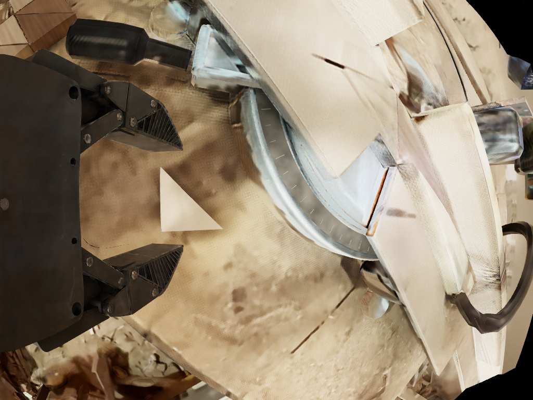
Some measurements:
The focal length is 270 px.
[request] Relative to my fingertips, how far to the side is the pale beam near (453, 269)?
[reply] Right by 0.271m
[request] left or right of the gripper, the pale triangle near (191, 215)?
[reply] Right
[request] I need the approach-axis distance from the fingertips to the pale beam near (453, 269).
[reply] 0.080m
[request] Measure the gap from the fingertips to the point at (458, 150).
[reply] 0.260m
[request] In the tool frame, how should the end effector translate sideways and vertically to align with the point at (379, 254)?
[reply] Right by 0.168m and down by 0.052m
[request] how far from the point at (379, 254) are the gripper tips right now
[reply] 0.183m
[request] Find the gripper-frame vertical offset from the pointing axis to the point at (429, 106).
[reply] Up by 0.114m
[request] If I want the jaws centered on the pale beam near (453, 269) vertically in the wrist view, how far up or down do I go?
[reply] Down by 0.079m
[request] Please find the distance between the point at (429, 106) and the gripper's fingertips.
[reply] 0.310m
